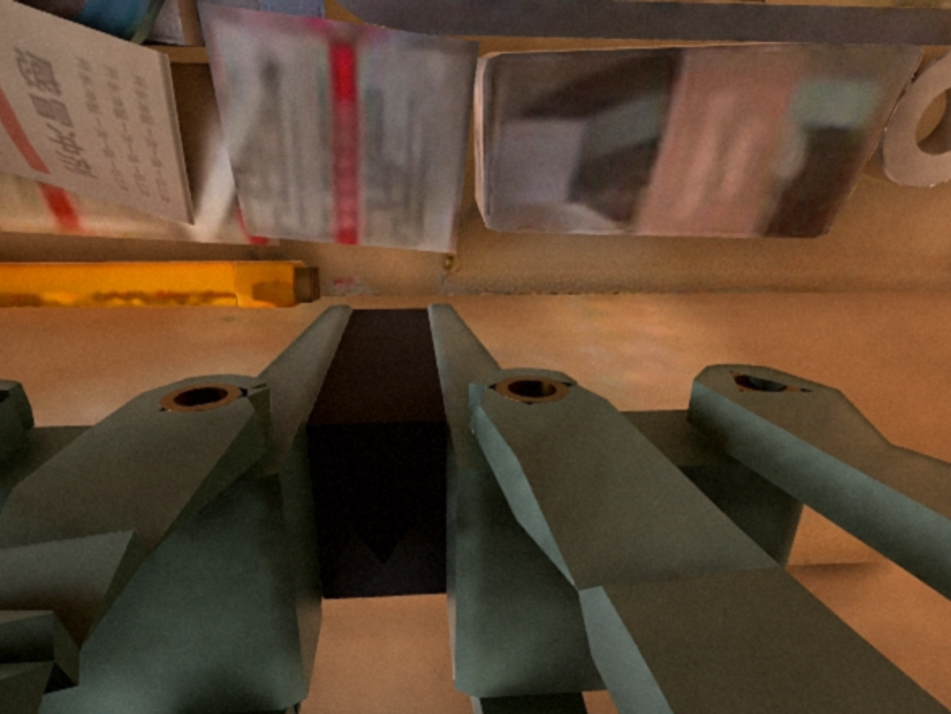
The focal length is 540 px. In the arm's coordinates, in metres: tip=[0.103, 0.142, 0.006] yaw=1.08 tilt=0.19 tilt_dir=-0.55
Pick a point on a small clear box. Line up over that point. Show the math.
Small clear box: at (597, 167)
Spot straight below the gripper: (399, 221)
Error right in the image ≈ 0.058 m
Error up in the image ≈ 0.021 m
Image right, in the arm's axes = (cos(yaw), sin(yaw)) = (cos(1.08), sin(1.08)) = (0.471, 0.882)
Image up, in the arm's axes = (-sin(yaw), cos(yaw)) = (-0.882, 0.471)
Move = error right · image right + error up · image up = 0.058 · (0.471, 0.882) + 0.021 · (-0.882, 0.471) = (0.009, 0.061) m
Goal = tip + move = (0.103, 0.142) + (0.009, 0.061) = (0.112, 0.203) m
Distance to move = √(0.009² + 0.061²) = 0.062 m
Lined up already (within 0.02 m)? 0.062 ≥ 0.02, so no
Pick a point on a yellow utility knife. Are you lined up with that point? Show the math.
Yellow utility knife: at (251, 289)
Spot straight below the gripper: (399, 221)
Error right in the image ≈ -0.047 m
Error up in the image ≈ -0.016 m
Image right, in the arm's axes = (cos(yaw), sin(yaw)) = (cos(1.08), sin(1.08)) = (0.471, 0.882)
Image up, in the arm's axes = (-sin(yaw), cos(yaw)) = (-0.882, 0.471)
Move = error right · image right + error up · image up = -0.047 · (0.471, 0.882) + (-0.016) · (-0.882, 0.471) = (-0.008, -0.049) m
Goal = tip + move = (0.103, 0.142) + (-0.008, -0.049) = (0.095, 0.093) m
Distance to move = √((-0.008)² + (-0.049)²) = 0.050 m
Lined up (within 0.02 m)? 0.050 ≥ 0.02, so no
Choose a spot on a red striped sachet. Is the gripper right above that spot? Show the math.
Red striped sachet: at (304, 164)
Spot straight below the gripper: (399, 221)
Error right in the image ≈ -0.029 m
Error up in the image ≈ 0.018 m
Image right, in the arm's axes = (cos(yaw), sin(yaw)) = (cos(1.08), sin(1.08)) = (0.471, 0.882)
Image up, in the arm's axes = (-sin(yaw), cos(yaw)) = (-0.882, 0.471)
Move = error right · image right + error up · image up = -0.029 · (0.471, 0.882) + 0.018 · (-0.882, 0.471) = (-0.030, -0.017) m
Goal = tip + move = (0.103, 0.142) + (-0.030, -0.017) = (0.073, 0.125) m
Distance to move = √((-0.030)² + (-0.017)²) = 0.034 m
Lined up (within 0.02 m)? 0.034 ≥ 0.02, so no
